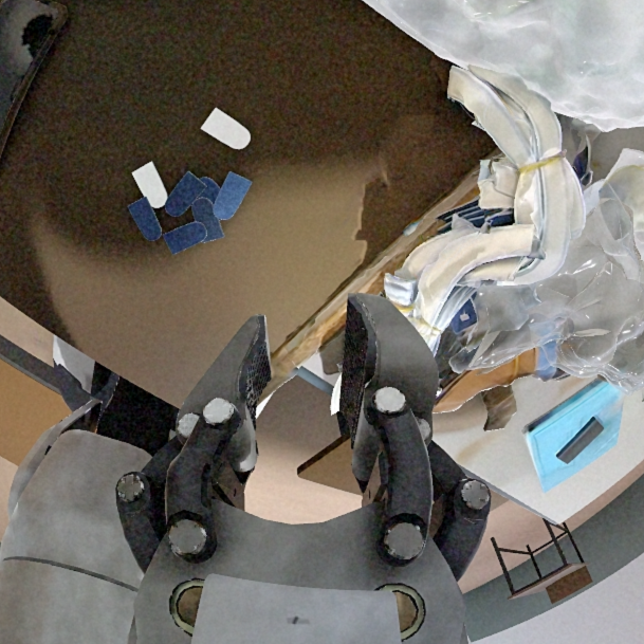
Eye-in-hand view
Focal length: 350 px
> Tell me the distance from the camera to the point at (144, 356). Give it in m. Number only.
0.321
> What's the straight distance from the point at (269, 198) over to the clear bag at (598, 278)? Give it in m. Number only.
0.270
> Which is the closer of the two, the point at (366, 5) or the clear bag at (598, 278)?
point at (366, 5)
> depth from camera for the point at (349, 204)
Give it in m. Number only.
0.269
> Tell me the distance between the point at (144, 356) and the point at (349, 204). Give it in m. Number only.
0.244
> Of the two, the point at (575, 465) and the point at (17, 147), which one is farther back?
point at (575, 465)
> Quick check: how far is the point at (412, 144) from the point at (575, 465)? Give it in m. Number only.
0.762
